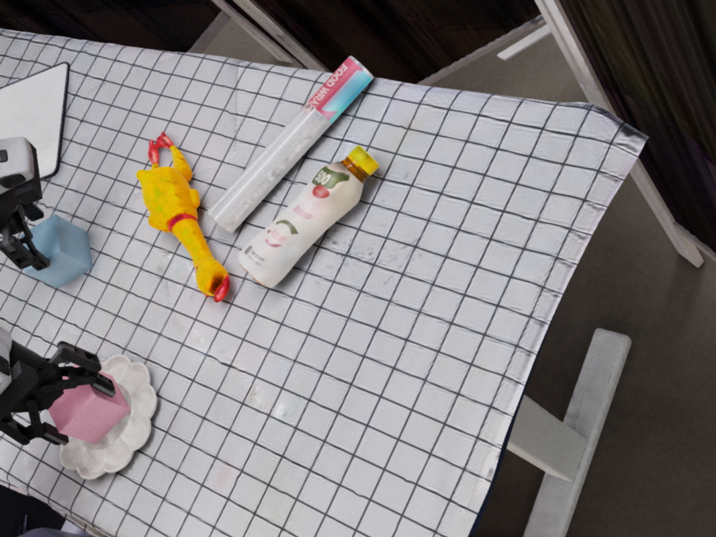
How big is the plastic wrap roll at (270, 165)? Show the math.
Real size ≈ 29.8 cm
Opposite edges: (217, 223), (363, 65)
Apparent size = √((363 - 217)² + (223 - 65)²) = 215 px
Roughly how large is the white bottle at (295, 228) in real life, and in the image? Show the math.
Real size ≈ 20.1 cm
Opposite edges: (251, 274), (359, 165)
Apparent size = √((359 - 251)² + (274 - 165)²) = 153 px
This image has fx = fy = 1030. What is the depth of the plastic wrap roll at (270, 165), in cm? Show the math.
Distance = focal length · real size / apparent size = 1030 · 29.8 / 215 = 142.8 cm
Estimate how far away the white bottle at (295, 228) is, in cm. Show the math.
Distance = focal length · real size / apparent size = 1030 · 20.1 / 153 = 135.3 cm
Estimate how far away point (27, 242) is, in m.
1.46
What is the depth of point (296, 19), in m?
1.83
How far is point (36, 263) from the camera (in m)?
1.49
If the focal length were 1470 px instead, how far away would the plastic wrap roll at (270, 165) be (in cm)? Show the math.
Distance = focal length · real size / apparent size = 1470 · 29.8 / 215 = 203.7 cm
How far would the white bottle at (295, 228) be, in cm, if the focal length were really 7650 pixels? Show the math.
Distance = focal length · real size / apparent size = 7650 · 20.1 / 153 = 1005.0 cm
